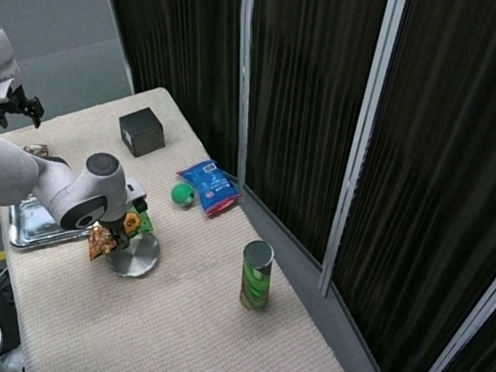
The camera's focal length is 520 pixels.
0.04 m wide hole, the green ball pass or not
no
